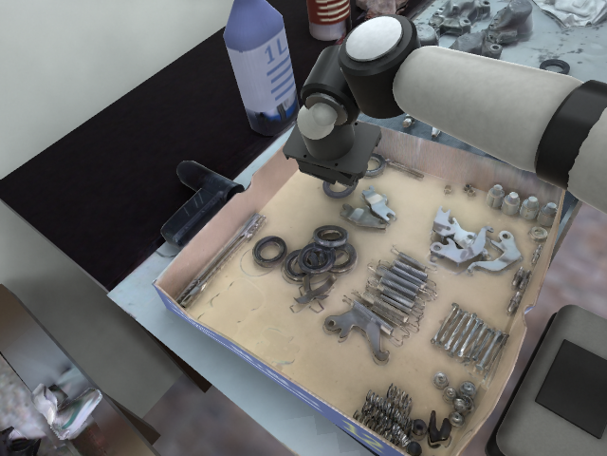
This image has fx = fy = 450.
> Tell me: the spot at (x=43, y=293) or the spot at (x=381, y=295), which is nearer the camera?
The spot at (x=381, y=295) is closer.
> For this photo, is the large black rubber seal at (x=277, y=241) or the spot at (x=582, y=193) closer to the camera?
The spot at (x=582, y=193) is the nearer one.
> With the spot at (x=343, y=422) as zero, what's the depth of the spot at (x=337, y=2)?
Estimated 430 millimetres.
